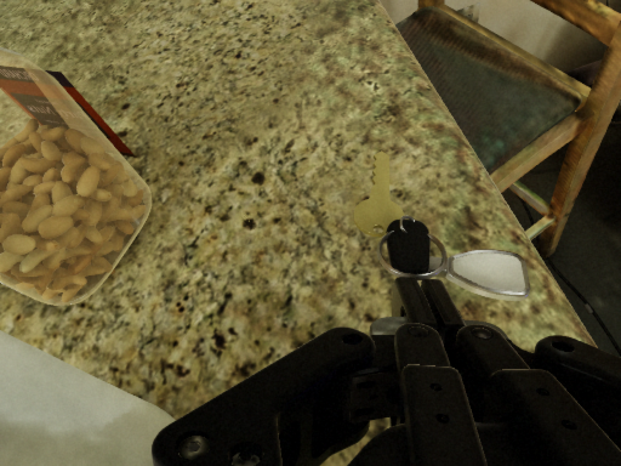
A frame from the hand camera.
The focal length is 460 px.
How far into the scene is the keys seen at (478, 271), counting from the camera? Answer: Approximately 18.0 centimeters.
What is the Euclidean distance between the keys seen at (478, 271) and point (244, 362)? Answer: Close to 16.4 centimeters.
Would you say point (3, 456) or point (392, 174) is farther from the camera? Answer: That would be point (392, 174).
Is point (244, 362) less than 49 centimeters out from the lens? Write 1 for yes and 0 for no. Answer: 1
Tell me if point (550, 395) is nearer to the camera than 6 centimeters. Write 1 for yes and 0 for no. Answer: 0
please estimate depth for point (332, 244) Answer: I'd estimate 31.5 centimeters.
